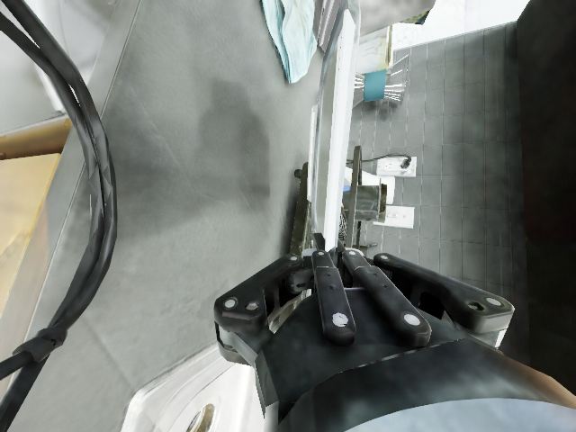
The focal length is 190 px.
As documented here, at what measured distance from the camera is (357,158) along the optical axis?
0.311 m

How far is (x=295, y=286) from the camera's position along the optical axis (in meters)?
0.116

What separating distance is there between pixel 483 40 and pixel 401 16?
17.19 inches

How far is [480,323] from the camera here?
7.4cm

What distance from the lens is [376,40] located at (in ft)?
1.807

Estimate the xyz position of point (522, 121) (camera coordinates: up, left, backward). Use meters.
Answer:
(0.255, -0.637, -0.513)

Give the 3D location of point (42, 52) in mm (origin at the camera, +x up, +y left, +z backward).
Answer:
(59, 89, -68)

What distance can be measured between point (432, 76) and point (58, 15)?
875mm

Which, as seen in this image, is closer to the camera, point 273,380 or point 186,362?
point 273,380

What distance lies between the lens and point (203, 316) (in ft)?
0.641

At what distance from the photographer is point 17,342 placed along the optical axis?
9.5 cm

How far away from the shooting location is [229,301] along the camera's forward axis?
0.267 ft

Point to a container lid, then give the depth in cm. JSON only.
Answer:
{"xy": [334, 105], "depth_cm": 10.2}

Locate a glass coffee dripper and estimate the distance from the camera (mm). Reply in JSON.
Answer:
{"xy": [368, 90], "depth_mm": 611}

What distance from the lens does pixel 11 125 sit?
7.88 inches

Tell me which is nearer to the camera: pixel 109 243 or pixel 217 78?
pixel 109 243

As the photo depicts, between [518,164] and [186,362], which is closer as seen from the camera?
[186,362]

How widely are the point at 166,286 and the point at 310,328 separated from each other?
0.138 m

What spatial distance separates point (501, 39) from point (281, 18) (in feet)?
2.528
